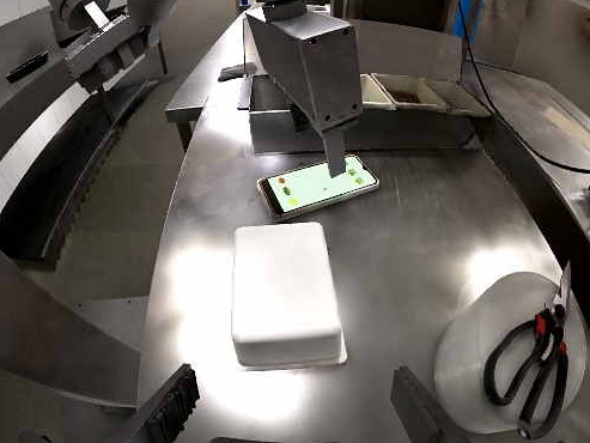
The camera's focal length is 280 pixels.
Camera distance of the white rectangular container near 297,265?
231 mm
depth of the off-white rectangular container near 443,88
483 mm
How far is the off-white rectangular container near 443,88 from the white rectangular container near 297,265?
516 mm
Estimate the distance between the camera and pixel 529,400.
121 mm
Pixel 84,237 is how far from pixel 352,183?
1663 mm
If you measured from the camera, how much farther would pixel 84,237 be than pixel 332,360?
1095 mm
